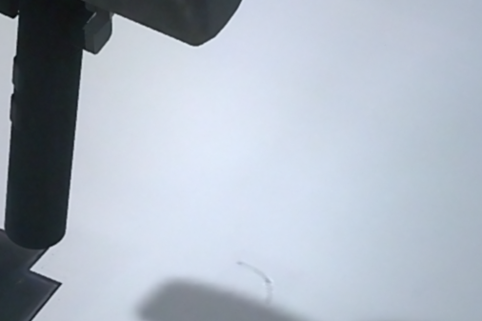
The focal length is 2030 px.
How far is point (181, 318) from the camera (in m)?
1.215
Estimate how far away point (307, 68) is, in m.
1.424
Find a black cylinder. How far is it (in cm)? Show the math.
Position in the image: (27, 218)
Endpoints: (9, 111), (77, 117)
Size in the image = √((77 - 9)² + (117 - 111)²) = 68 px
Real size ≈ 3.5 cm
Depth = focal length · real size / size in the image = 2030 · 3.5 / 68 = 104.5 cm
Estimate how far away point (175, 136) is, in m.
1.354
